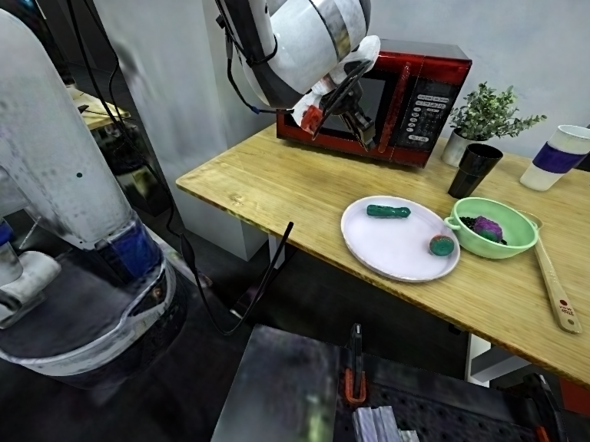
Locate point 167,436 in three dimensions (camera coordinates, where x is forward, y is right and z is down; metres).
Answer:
(0.893, -0.480, 0.813)

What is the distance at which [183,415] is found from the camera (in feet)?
3.075

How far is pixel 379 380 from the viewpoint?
366 millimetres

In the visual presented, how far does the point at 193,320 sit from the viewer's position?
1.206m

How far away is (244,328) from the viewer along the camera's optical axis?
1183mm

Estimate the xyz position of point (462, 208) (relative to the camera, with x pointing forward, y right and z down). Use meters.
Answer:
(0.570, 0.404, -0.031)

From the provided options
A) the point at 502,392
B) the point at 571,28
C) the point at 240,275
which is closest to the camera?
the point at 502,392

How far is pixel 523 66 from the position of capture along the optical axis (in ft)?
2.440

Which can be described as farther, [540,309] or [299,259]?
[299,259]

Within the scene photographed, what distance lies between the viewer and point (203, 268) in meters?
1.432

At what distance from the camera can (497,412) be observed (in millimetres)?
341

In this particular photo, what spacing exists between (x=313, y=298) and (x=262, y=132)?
898mm

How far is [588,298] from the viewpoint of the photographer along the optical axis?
44.0 cm

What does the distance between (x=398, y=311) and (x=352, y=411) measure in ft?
3.532

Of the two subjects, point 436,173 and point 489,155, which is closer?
point 489,155

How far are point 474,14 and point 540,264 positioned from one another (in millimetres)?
776

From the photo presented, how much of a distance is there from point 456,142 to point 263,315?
3.636 ft
